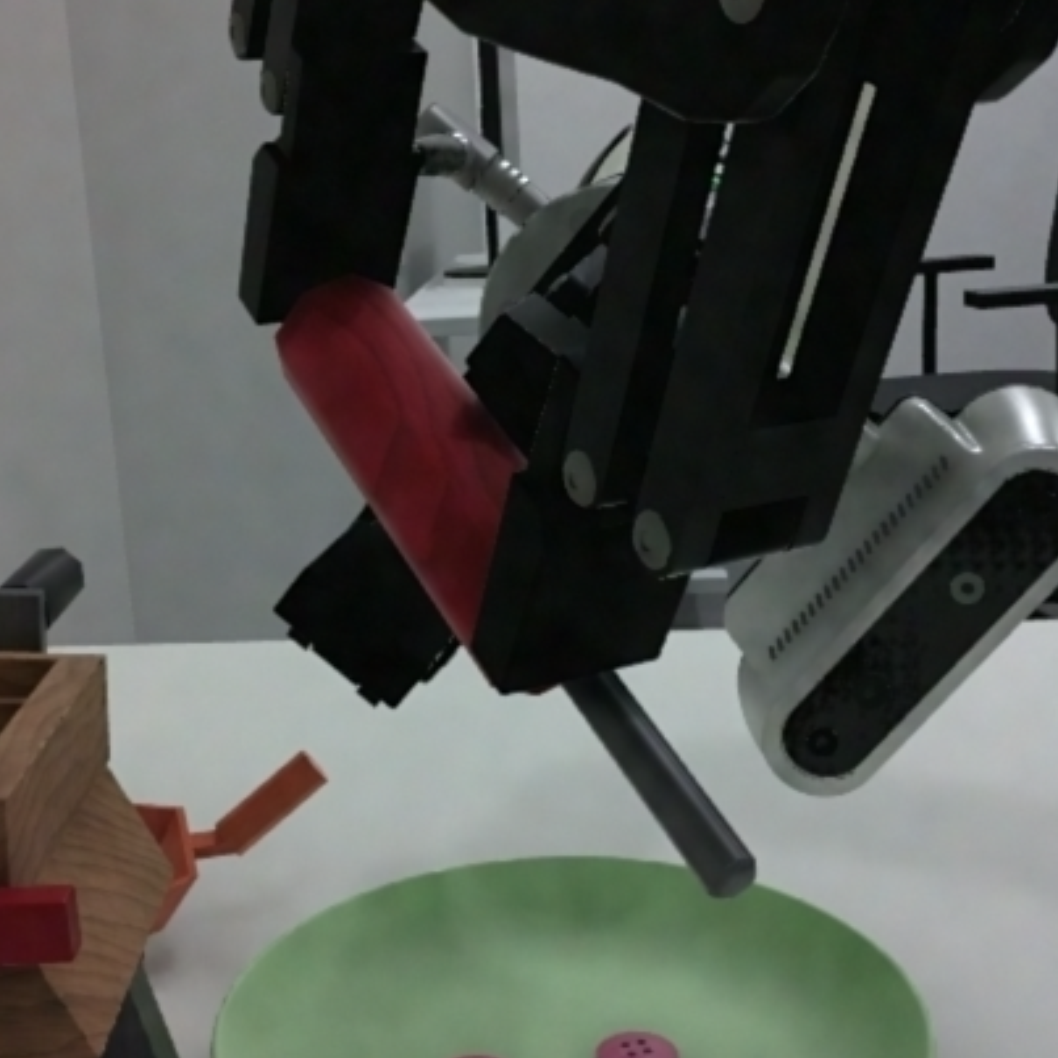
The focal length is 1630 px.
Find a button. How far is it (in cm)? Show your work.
Location: (641, 1051)
Opposite edges: (595, 1056), (679, 1056)
Span in pixels = 679 - 595 = 84 px
Real span ≈ 2.3 cm
Depth = focal length * real span / span in pixels = 1630 * 2.3 / 84 = 44.6 cm
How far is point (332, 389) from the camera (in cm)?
17.6
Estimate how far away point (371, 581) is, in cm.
18.1
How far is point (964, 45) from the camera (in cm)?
10.2
